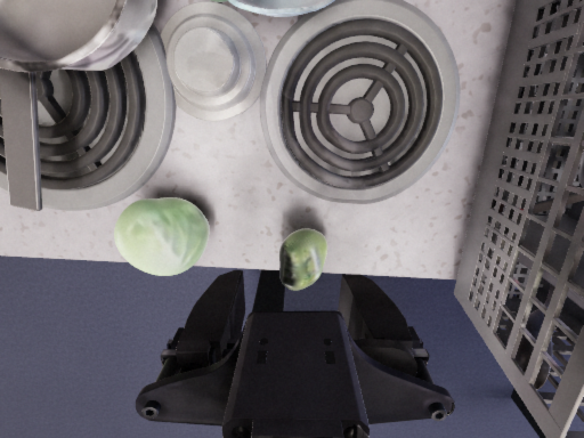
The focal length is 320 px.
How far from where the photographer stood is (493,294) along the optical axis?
7.46 inches

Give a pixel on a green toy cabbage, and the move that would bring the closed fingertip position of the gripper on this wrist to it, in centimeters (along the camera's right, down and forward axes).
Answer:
[155,224], offset (-7.6, -3.6, 1.1)

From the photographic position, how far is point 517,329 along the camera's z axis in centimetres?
16.4

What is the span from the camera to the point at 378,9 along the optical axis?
0.18 m

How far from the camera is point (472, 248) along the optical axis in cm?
21.8

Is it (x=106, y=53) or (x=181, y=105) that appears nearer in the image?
(x=106, y=53)

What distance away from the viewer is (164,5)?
0.604 feet

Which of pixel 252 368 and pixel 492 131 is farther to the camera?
pixel 492 131

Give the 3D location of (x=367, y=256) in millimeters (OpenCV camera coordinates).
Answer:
(56, 28, 237)

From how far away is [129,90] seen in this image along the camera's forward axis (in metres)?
0.19

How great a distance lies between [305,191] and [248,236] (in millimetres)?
55

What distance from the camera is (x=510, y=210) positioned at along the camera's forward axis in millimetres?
177

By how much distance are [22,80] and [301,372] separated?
0.596ft

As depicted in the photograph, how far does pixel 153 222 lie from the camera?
176mm

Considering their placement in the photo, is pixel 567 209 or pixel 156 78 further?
pixel 567 209

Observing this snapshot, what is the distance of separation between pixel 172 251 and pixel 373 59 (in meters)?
0.16

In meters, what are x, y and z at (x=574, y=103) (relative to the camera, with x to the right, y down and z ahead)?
(0.229, -0.094, 0.259)

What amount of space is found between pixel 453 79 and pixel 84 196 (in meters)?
0.25

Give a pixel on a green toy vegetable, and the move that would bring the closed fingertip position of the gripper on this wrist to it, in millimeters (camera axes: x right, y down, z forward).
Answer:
(310, 253), offset (11, -17, 33)
